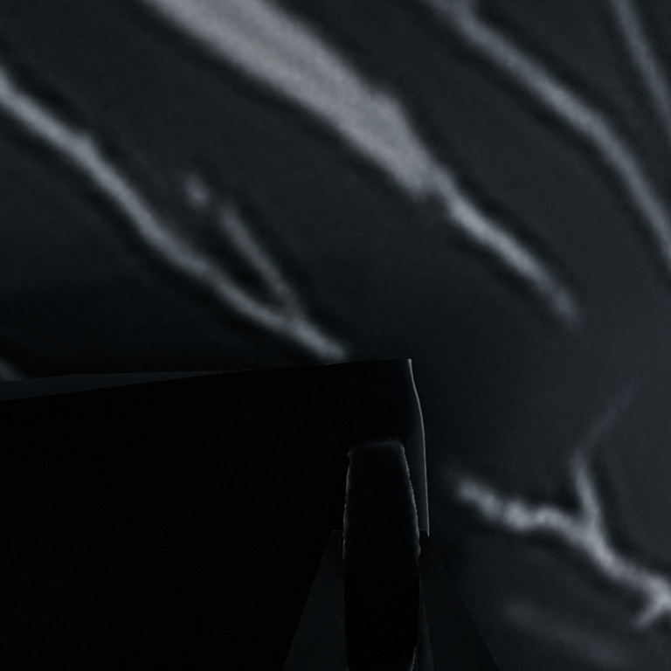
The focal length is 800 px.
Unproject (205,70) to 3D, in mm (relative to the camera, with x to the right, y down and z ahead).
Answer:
(-25, -52, 158)

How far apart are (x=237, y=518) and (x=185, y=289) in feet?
0.194

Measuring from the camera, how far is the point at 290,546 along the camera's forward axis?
0.371ft

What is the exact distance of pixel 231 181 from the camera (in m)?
0.160

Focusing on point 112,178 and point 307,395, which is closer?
point 307,395

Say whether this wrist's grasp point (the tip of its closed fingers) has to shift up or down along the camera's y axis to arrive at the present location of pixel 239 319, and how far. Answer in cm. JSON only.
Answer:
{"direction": "up", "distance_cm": 3.1}

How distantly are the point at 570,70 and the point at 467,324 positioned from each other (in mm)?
60

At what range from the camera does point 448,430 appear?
0.173 metres

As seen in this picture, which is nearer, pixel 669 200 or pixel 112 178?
pixel 112 178

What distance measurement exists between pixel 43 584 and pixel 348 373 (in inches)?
2.05

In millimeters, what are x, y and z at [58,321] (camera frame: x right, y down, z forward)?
(-53, -3, 154)

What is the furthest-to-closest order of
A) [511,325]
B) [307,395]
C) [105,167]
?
[511,325], [105,167], [307,395]

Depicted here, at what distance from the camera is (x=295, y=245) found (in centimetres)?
16.3

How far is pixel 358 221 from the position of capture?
0.166 meters

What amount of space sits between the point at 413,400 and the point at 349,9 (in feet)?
0.284

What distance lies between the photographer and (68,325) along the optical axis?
0.507 feet

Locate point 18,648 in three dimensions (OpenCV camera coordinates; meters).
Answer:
(-0.044, 0.043, 0.111)

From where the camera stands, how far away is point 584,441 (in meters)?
0.180

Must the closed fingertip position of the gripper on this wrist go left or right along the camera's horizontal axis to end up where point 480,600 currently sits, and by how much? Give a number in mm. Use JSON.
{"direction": "right", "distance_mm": 26}

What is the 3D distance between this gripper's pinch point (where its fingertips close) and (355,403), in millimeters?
19

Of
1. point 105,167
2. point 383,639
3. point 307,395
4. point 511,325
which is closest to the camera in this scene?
point 383,639

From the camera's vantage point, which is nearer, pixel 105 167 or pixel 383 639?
pixel 383 639

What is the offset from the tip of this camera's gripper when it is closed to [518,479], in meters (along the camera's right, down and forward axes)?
(0.035, 0.004, 0.064)

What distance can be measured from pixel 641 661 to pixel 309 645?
130mm

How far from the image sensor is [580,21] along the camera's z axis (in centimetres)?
17.5

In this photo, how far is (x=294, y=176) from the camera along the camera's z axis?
0.534 ft
